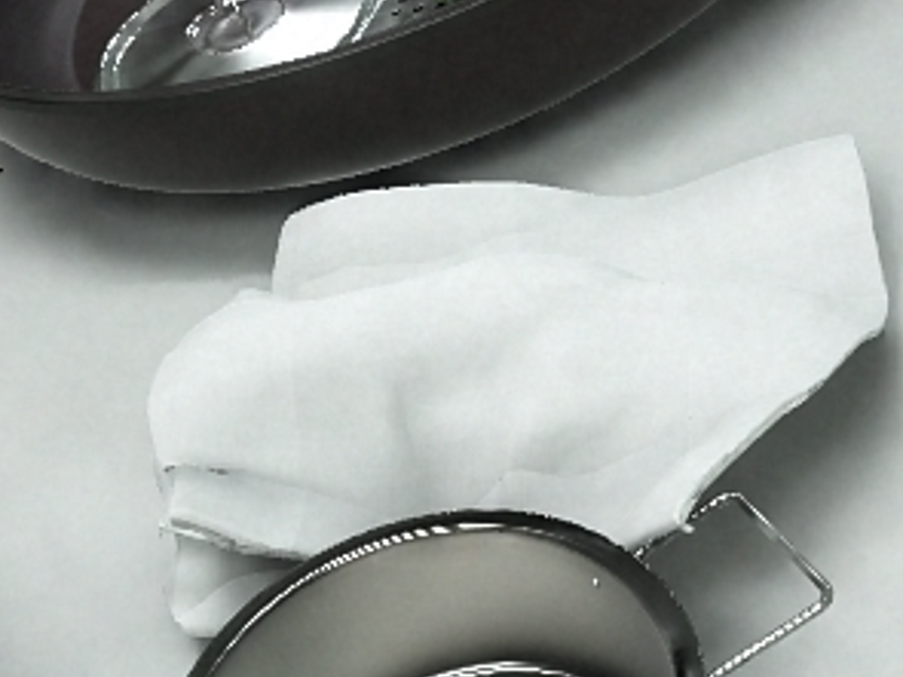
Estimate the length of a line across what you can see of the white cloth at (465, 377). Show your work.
True size ~ 15.4 cm
Edge pixels: (153, 441), (887, 291)
Size in the image = sqrt((887 - 153)**2 + (441 - 291)**2) = 749 px
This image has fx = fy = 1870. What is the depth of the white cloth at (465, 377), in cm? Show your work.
Depth = focal length * true size / size in the image = 1870 * 15.4 / 749 = 38.4 cm
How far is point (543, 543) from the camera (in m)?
0.339
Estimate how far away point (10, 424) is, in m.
0.491
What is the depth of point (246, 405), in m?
0.383
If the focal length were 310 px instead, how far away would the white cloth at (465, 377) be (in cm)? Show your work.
Depth = focal length * true size / size in the image = 310 * 15.4 / 749 = 6.4 cm
